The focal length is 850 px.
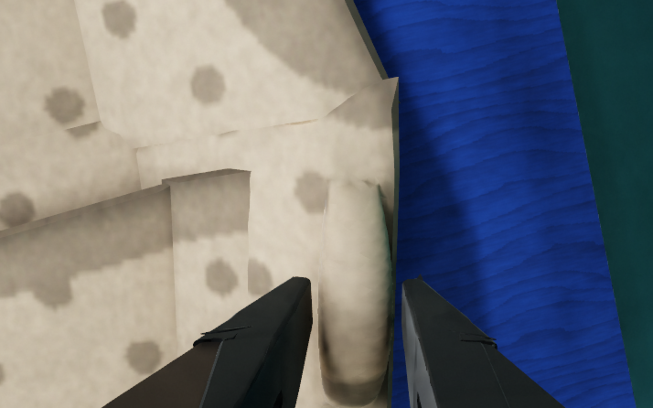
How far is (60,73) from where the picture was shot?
0.195 meters

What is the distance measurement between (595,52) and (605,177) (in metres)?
0.047

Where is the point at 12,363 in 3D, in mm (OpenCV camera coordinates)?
(-72, 37, 200)

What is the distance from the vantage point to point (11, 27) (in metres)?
0.192

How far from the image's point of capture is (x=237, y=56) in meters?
0.180

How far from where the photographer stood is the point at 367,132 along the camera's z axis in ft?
0.547

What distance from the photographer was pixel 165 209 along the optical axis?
0.193 meters

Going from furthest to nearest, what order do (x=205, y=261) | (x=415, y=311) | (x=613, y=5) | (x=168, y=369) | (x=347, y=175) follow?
(x=613, y=5), (x=205, y=261), (x=347, y=175), (x=415, y=311), (x=168, y=369)

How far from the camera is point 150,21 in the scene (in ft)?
0.615

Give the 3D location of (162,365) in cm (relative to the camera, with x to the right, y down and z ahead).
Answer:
(-3.8, 3.8, 20.2)

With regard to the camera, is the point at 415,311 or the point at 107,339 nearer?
the point at 415,311

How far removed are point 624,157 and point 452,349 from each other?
213 mm

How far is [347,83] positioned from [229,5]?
0.032 m

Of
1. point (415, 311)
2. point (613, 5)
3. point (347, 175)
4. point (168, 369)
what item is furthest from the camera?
point (613, 5)

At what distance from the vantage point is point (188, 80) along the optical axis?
186 millimetres

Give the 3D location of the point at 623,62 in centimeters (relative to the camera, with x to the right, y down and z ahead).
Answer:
(11.0, -5.2, 30.6)

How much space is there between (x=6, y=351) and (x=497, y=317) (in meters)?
0.120

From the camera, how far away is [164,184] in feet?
0.633

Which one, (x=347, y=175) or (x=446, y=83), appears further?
(x=446, y=83)

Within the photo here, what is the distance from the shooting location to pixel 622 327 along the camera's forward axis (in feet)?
1.072

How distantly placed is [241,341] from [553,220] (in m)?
0.116

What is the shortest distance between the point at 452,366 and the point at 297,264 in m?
0.059

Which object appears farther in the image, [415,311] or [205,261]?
[205,261]
